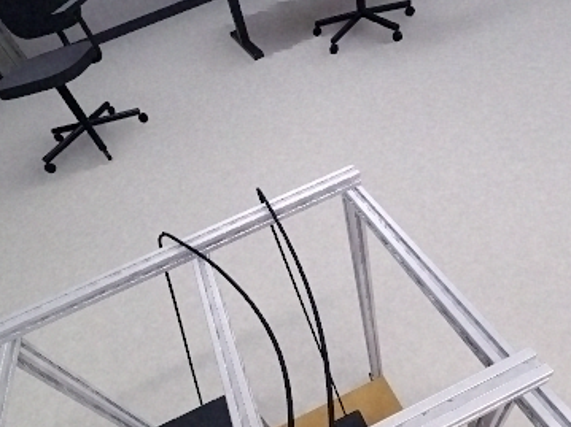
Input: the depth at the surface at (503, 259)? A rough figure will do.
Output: around 108 cm
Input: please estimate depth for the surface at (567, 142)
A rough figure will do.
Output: around 134 cm
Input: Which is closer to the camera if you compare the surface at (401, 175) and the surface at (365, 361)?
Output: the surface at (365, 361)
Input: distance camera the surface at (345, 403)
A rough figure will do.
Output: around 81 cm
